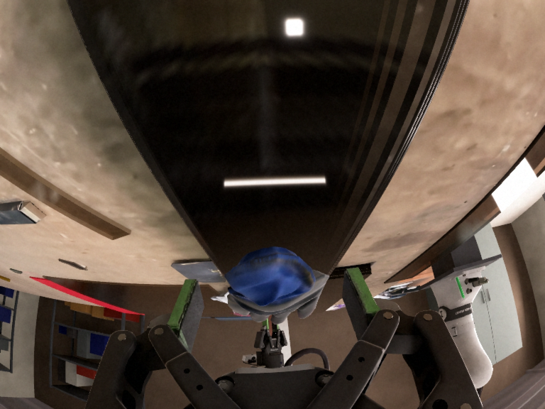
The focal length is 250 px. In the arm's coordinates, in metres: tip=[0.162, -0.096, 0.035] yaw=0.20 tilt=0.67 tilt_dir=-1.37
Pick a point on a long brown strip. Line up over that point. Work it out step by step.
Long brown strip: at (502, 199)
Going straight down, the gripper lands at: (270, 264)
Error right in the picture ≈ 0.319 m
Error up in the picture ≈ -0.057 m (as if seen from straight overhead; perspective puts the point's pixel above the landing spot)
Picture right, in the arm's axes = (cos(yaw), sin(yaw)) = (cos(0.20), sin(0.20)) = (0.980, 0.199)
Picture up, in the arm's axes = (-sin(yaw), cos(yaw)) = (-0.199, 0.980)
Move = error right × picture right + error up × picture up = 0.319 × (0.980, 0.199) + (-0.057) × (-0.199, 0.980) = (0.324, 0.008) m
Goal = tip + move = (0.162, -0.096) + (0.324, 0.008) = (0.486, -0.088) m
Distance to move = √(0.324² + 0.008²) = 0.324 m
Lined up already (within 0.02 m)? 0.324 ≥ 0.02, so no
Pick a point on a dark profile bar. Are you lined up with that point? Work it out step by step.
Dark profile bar: at (28, 212)
Going straight down, the gripper lands at: (270, 264)
Error right in the picture ≈ -0.270 m
Error up in the picture ≈ 0.003 m
Picture right, in the arm's axes = (cos(yaw), sin(yaw)) = (cos(0.20), sin(0.20)) = (0.980, 0.199)
Picture up, in the arm's axes = (-sin(yaw), cos(yaw)) = (-0.199, 0.980)
Move = error right × picture right + error up × picture up = -0.270 × (0.980, 0.199) + 0.003 × (-0.199, 0.980) = (-0.265, -0.051) m
Goal = tip + move = (0.162, -0.096) + (-0.265, -0.051) = (-0.103, -0.147) m
Distance to move = √((-0.265)² + (-0.051)²) = 0.270 m
Lined up (within 0.02 m)? 0.270 ≥ 0.02, so no
